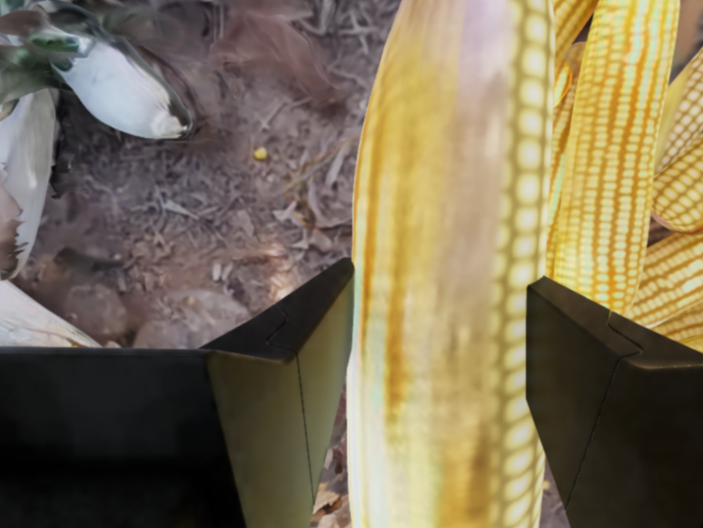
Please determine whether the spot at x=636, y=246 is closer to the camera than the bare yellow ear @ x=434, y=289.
nope
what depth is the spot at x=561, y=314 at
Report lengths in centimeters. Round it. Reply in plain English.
From the viewpoint of this photo, the spot at x=561, y=314 is 7 cm away.
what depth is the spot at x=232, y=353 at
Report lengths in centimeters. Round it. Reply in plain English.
Looking through the camera, the spot at x=232, y=353 is about 4 cm away.
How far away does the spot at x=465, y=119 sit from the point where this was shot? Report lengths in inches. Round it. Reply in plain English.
The camera sees the spot at x=465, y=119 at a depth of 3 in.
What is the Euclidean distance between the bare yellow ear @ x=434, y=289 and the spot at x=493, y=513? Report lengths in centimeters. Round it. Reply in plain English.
The segment joining the bare yellow ear @ x=434, y=289 and the spot at x=493, y=513 has a length of 5 cm.
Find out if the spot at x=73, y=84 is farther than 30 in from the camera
nope
